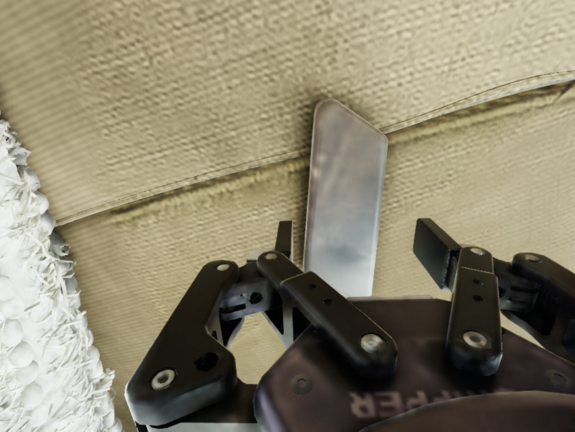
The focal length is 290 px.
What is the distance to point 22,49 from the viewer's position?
15.9 centimetres

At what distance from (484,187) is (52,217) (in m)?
0.288

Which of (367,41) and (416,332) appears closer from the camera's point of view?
(416,332)

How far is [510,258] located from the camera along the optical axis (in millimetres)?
209

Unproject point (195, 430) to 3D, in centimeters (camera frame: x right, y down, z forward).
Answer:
(-2.1, 5.0, 7.0)

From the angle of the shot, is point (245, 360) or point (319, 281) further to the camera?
point (245, 360)

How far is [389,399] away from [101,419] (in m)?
0.283

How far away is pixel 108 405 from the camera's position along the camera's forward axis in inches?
9.79

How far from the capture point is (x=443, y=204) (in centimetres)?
19.0

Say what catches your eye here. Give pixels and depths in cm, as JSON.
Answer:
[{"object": "elongated block", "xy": [343, 238], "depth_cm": 18.8}]

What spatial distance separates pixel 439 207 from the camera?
0.191 metres

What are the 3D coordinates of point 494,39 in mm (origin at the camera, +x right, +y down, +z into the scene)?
(111, -94, 150)

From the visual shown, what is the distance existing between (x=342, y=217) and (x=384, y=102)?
7.1 centimetres

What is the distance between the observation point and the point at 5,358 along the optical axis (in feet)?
0.580

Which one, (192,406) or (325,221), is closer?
(192,406)

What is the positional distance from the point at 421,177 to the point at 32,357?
0.863 ft

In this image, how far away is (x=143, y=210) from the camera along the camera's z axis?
202 millimetres

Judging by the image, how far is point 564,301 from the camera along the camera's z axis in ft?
0.302
